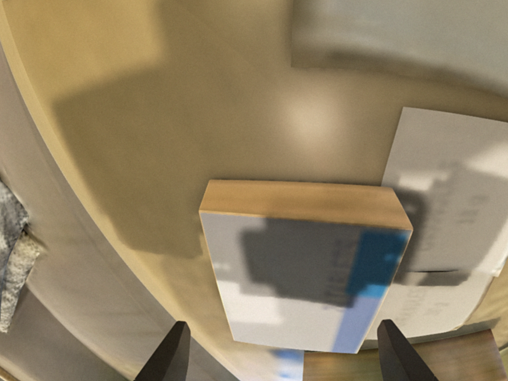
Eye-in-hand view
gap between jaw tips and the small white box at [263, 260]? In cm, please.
3.4 cm.
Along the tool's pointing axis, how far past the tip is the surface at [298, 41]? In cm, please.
2.9 cm.
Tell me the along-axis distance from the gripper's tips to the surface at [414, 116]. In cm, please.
2.8 cm.
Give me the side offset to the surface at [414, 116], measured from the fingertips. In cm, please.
4.4 cm right.
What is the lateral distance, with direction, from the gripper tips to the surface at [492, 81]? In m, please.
0.073 m right.
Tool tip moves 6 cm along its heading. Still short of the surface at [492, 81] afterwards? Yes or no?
No.
